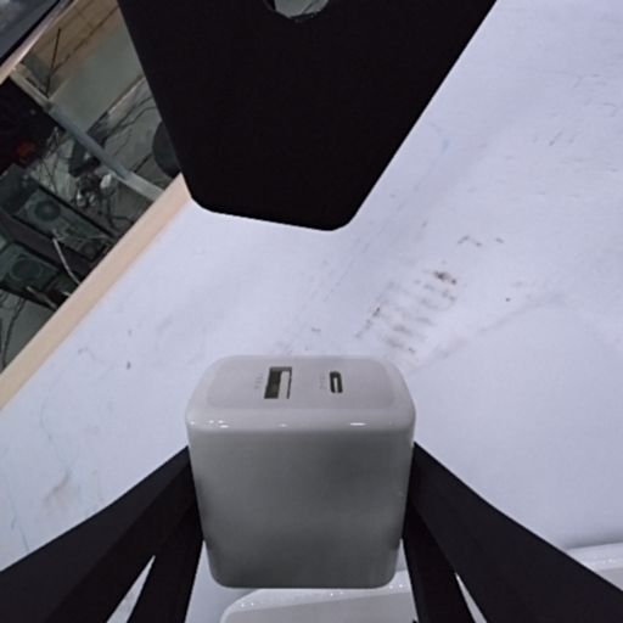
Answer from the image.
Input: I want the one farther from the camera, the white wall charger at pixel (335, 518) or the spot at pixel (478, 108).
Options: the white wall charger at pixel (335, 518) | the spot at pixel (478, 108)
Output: the spot at pixel (478, 108)
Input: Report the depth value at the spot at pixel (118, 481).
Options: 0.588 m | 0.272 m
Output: 0.272 m
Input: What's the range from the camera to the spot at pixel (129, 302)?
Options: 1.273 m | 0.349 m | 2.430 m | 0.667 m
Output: 0.349 m
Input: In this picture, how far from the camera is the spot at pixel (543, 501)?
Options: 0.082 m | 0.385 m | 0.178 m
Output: 0.178 m
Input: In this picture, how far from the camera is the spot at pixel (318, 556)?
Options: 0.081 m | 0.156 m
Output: 0.081 m
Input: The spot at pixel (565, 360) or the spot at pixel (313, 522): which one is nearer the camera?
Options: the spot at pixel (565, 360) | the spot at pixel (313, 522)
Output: the spot at pixel (313, 522)
